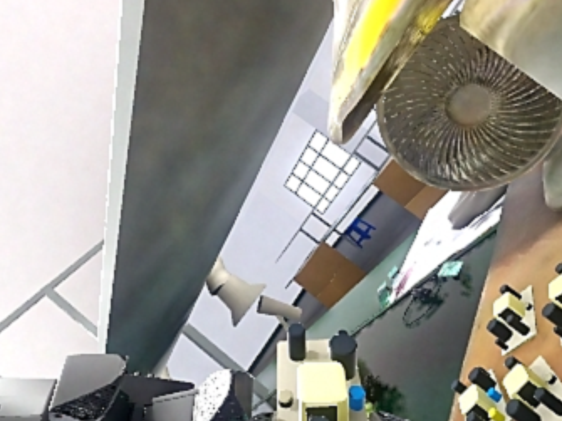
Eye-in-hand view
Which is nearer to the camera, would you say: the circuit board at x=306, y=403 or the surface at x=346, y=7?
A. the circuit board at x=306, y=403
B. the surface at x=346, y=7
B
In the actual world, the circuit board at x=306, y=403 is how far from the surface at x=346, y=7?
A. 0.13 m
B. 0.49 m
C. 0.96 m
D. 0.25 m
A
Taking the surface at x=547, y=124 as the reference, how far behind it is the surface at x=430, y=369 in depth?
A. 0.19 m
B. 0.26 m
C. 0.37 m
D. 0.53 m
B
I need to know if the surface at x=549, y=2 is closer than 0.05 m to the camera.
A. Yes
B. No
B
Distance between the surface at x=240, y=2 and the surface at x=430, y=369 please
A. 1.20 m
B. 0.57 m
B
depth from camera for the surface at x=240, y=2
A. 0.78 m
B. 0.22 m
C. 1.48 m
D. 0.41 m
D
